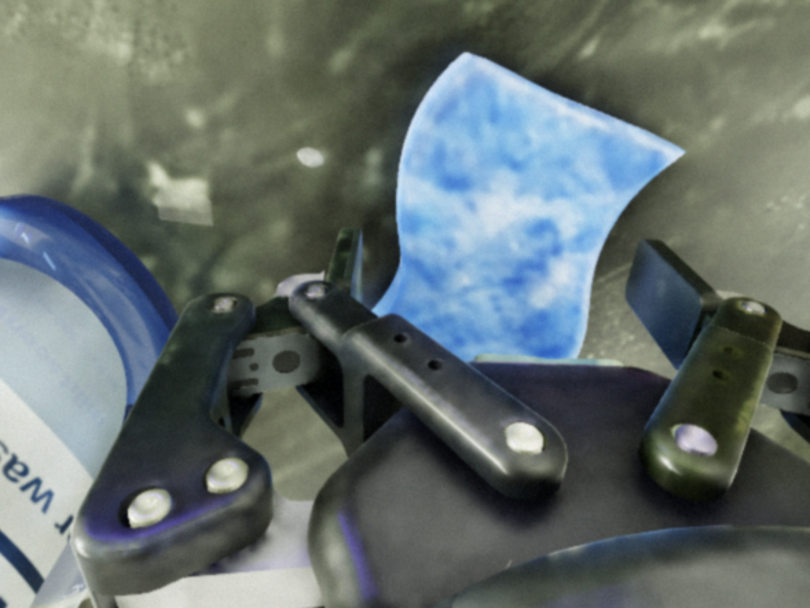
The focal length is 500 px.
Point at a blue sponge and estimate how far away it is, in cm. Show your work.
Position in the image: (475, 264)
Opposite edges: (400, 163), (595, 266)
Span in pixels = sqrt((595 - 400)^2 + (266 - 163)^2) = 221 px
Real span ≈ 6.9 cm
Distance from the camera = focal length * real span / span in pixels = 500 * 6.9 / 221 = 15.6 cm
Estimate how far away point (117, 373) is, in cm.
15.1
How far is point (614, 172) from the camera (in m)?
0.145
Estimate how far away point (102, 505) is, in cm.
6.3
